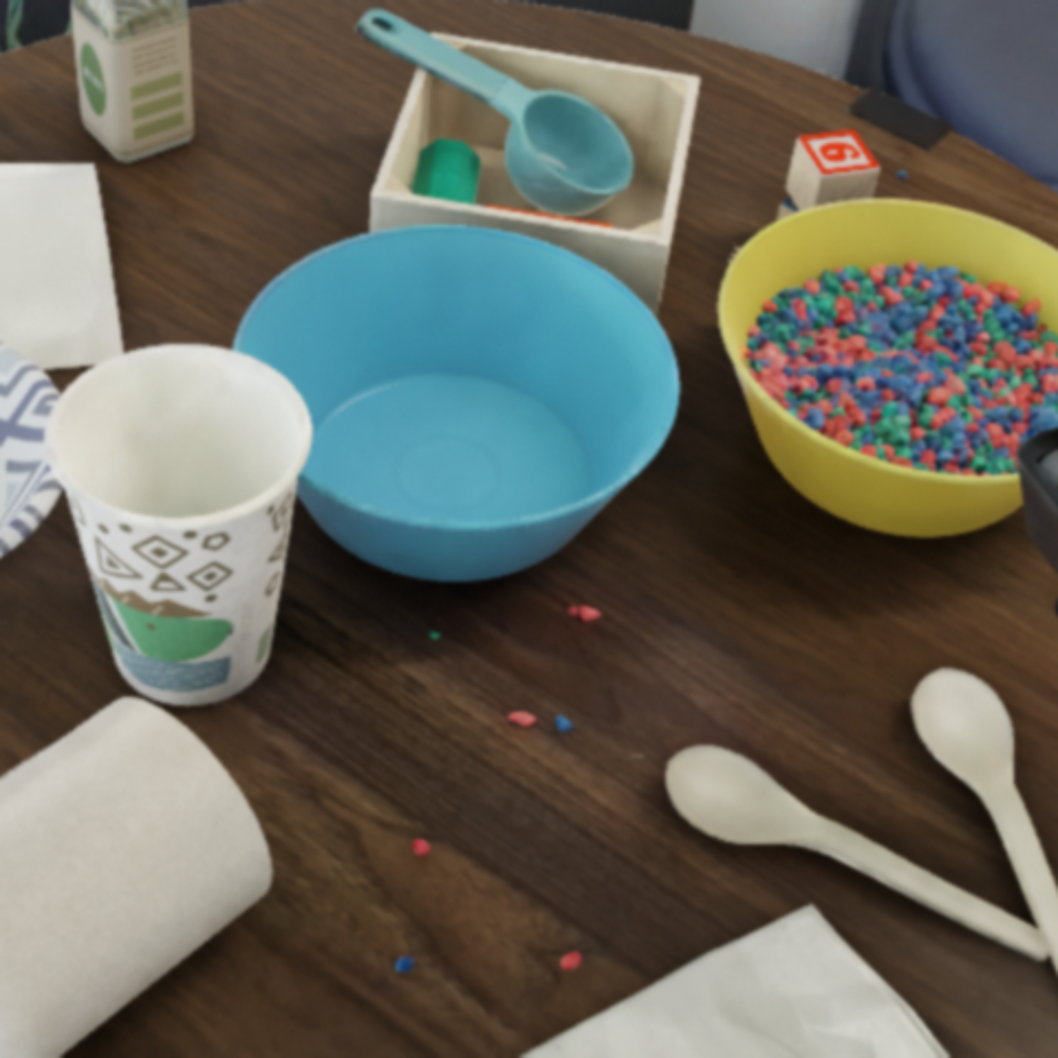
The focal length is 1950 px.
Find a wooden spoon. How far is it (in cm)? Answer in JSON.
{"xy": [975, 735], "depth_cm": 74.4}
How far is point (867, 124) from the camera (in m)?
1.022
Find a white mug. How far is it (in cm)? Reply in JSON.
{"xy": [16, 876], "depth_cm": 57.8}
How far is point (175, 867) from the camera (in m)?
0.600
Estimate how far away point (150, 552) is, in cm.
64.7
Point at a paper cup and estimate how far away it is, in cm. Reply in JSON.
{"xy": [155, 448], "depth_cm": 71.4}
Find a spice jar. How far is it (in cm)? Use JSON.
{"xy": [139, 51], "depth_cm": 90.2}
